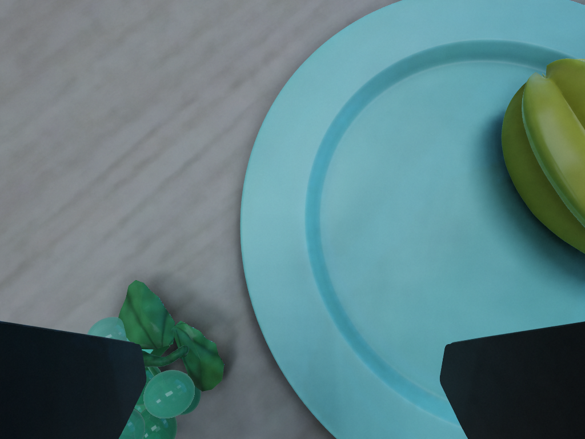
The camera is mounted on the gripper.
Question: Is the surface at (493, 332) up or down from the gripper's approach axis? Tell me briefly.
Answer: The gripper should go down.

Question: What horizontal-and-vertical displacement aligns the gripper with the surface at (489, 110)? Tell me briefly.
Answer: Go 100 mm to the right and 51 mm up.

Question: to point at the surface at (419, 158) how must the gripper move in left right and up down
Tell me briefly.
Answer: Shift 63 mm to the right and 29 mm up.

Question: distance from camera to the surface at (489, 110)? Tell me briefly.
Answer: Depth: 191 mm.

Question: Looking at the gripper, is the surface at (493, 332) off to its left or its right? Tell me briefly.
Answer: For the surface at (493, 332), it's right.

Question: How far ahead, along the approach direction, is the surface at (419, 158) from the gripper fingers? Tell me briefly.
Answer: Approx. 110 mm.

